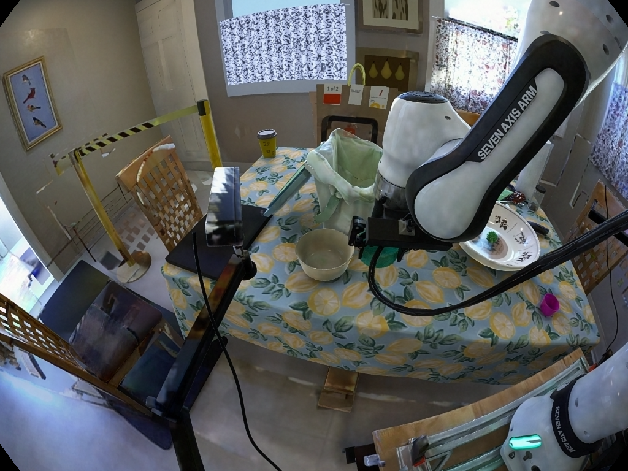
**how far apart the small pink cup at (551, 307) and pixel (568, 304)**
0.093 m

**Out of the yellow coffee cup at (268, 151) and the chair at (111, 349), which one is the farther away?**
the yellow coffee cup

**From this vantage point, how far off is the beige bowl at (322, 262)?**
0.677 m

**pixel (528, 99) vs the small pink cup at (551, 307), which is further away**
the small pink cup at (551, 307)

